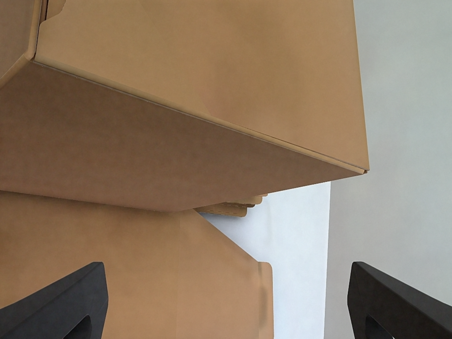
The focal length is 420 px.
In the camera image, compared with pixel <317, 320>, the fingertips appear higher.
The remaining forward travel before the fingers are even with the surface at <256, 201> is 22.6 cm.
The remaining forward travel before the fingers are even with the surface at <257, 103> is 5.1 cm.
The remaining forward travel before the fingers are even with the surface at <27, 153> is 5.8 cm.
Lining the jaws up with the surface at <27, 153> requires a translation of 7.8 cm to the left and 1.5 cm up.
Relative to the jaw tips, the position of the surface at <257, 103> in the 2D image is higher.
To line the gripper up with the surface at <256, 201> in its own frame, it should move 2.5 cm to the right and 9.3 cm down.
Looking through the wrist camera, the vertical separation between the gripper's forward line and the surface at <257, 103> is 3.7 cm up.
